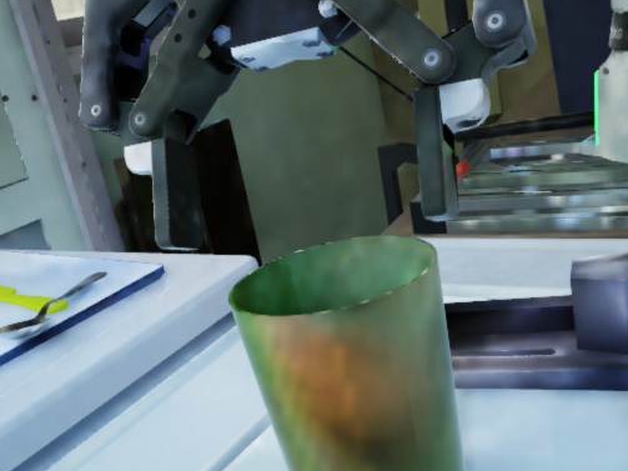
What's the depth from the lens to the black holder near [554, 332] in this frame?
37.3 centimetres.
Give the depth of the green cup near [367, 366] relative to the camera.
21.9 centimetres.
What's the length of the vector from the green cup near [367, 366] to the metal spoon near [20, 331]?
35.1 centimetres.
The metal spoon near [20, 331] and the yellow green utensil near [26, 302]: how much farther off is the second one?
8.4 centimetres.
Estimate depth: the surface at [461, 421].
32.7 centimetres.
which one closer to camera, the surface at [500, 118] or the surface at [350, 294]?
The surface at [350, 294].
